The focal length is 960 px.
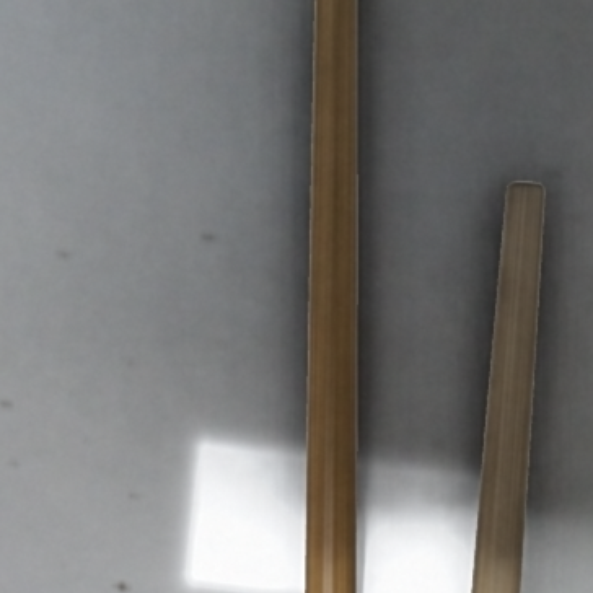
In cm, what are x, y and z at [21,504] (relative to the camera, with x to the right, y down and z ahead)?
(-3.7, 2.9, 13.3)

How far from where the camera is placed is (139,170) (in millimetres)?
121

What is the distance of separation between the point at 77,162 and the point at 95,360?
0.083 feet

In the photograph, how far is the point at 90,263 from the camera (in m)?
0.124

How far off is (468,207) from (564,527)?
0.043 metres

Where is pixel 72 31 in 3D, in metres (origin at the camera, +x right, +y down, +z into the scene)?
(-0.027, -0.031, 0.119)

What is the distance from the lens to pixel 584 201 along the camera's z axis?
11.3cm

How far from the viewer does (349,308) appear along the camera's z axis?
0.376 feet

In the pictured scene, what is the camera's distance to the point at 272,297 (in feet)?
0.398

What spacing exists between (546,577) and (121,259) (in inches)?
2.71

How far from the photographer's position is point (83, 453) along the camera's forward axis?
130 millimetres

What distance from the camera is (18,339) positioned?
0.420 ft

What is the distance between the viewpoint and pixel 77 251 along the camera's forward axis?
124 millimetres

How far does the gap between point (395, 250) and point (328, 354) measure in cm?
1.5
